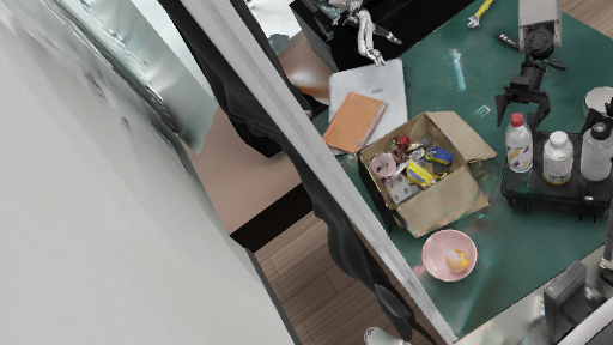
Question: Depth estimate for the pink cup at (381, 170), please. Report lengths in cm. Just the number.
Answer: 160

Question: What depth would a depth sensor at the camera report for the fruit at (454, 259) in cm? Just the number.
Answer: 137

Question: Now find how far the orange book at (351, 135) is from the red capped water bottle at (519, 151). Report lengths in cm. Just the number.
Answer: 62

